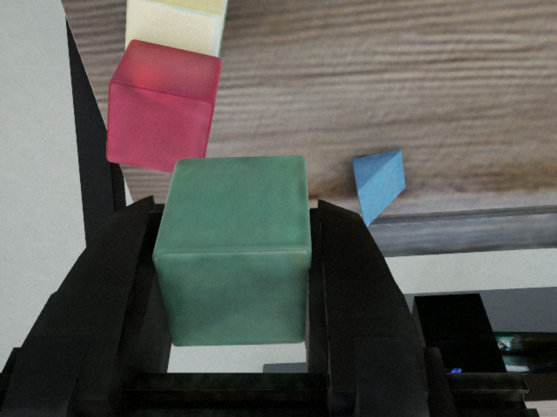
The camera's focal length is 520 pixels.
Operator: you're the gripper. is the red cube block at pixel [149, 94] less than 11 cm from your fingertips?
Robot: Yes.
Operator: How far forward until the jaws are level with the blue triangle block at pixel [372, 190]?
Robot: 14.3 cm.
Operator: Quick one: lateral offset from the jaws to the blue triangle block at pixel [372, 190]?
Robot: Right 6.1 cm.
